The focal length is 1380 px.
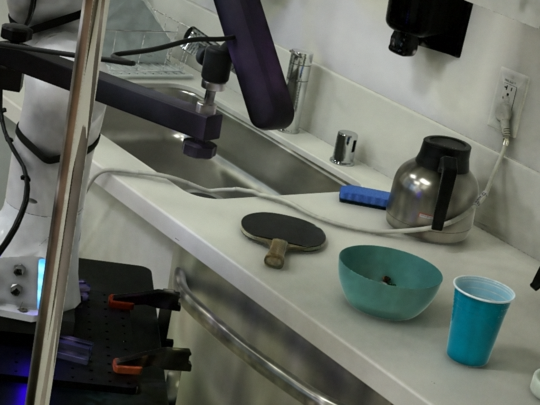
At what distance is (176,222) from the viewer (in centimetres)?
240.4

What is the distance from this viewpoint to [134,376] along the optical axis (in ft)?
6.231

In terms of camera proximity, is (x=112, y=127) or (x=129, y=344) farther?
(x=112, y=127)

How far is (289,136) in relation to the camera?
9.926 ft

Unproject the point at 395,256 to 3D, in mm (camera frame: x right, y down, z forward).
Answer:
(207, 89, 2276)

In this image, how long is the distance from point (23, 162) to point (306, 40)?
1.339 metres

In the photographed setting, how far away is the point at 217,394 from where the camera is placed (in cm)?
234.5

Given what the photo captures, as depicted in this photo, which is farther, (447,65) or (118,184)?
(447,65)

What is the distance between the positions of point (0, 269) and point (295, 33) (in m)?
1.394

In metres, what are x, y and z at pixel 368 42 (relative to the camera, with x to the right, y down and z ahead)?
(0.209, -0.341, 2.931)

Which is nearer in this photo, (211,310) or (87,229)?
(211,310)

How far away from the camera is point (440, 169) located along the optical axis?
2.505 m

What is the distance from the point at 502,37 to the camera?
8.606 feet

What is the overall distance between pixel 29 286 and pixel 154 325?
25.8 centimetres

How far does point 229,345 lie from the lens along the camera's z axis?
7.197 ft

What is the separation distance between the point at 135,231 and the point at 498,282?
2.541 ft

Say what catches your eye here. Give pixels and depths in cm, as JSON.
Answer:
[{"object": "blue sponge eraser", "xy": [355, 194], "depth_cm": 266.0}, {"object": "teal bowl", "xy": [365, 286], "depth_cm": 213.1}, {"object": "black ping pong paddle", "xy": [311, 238], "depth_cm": 241.2}, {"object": "small chrome sink fitting", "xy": [344, 140], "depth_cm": 288.2}]

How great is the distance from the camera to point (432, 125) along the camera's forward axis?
276.9 cm
